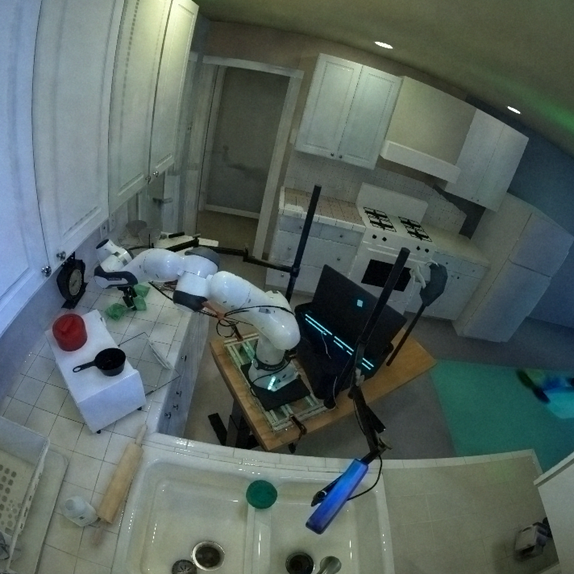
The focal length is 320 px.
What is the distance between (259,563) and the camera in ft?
2.249

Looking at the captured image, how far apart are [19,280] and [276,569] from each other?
116.6cm

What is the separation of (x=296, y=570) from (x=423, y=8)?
2215 millimetres

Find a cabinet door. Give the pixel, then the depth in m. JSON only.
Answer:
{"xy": [85, 102], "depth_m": 0.671}

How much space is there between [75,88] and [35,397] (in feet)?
3.382

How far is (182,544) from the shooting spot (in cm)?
79.9

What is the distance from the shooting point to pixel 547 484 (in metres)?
0.475

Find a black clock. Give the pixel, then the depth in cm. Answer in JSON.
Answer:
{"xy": [75, 272], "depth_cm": 123.3}

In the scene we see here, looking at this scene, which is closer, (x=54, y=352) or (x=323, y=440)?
(x=54, y=352)

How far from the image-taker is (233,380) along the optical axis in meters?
1.342

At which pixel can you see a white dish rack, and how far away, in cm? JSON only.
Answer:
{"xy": [22, 454], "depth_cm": 67.1}

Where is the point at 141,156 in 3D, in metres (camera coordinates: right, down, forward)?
(-0.616, -0.552, 1.192)

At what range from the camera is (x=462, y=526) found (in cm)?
81.5

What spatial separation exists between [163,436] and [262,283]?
2.445 meters

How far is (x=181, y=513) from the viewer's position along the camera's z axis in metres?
0.892

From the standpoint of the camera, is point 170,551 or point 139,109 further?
point 139,109

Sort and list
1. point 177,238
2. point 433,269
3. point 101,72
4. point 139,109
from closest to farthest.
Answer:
point 101,72, point 139,109, point 433,269, point 177,238

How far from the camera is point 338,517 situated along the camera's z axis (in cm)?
98.9

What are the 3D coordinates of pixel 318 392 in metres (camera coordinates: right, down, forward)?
(0.133, 0.453, 1.331)

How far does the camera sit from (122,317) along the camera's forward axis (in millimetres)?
1313
